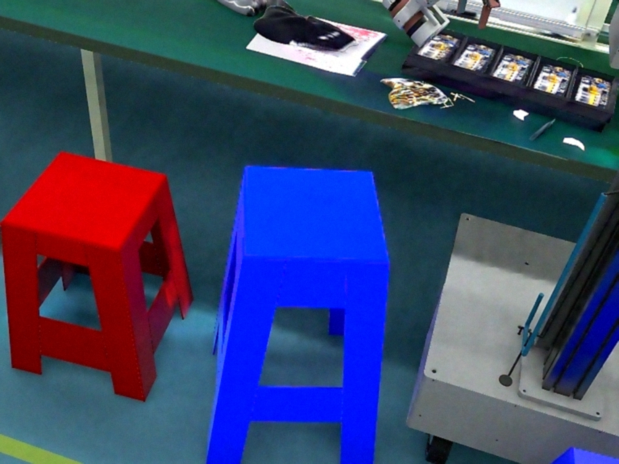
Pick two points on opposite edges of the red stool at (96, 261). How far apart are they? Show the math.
Real size: about 51.2 cm
Edge pixels: (70, 362), (121, 165)
Size in the image = sqrt((121 - 70)^2 + (362 - 165)^2) = 203 px
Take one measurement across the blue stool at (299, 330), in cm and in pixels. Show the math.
Real size: about 57.7 cm
Edge pixels: (294, 421), (309, 169)
Size in the image = sqrt((309 - 294)^2 + (421 - 169)^2) = 252 px
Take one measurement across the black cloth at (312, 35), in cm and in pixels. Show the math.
Real size: about 25.2 cm
Edge pixels: (259, 18), (349, 47)
Size in the image = sqrt((349 - 259)^2 + (47 - 18)^2) = 95 px
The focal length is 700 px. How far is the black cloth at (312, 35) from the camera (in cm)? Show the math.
Depth = focal length * real size / size in the image = 700 * 25.2 / 95 = 185.7 cm
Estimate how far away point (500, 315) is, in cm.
160.0
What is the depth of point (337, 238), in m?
1.37
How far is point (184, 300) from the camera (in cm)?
199.2
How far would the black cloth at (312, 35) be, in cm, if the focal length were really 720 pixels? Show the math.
Depth = focal length * real size / size in the image = 720 * 25.2 / 95 = 191.0 cm
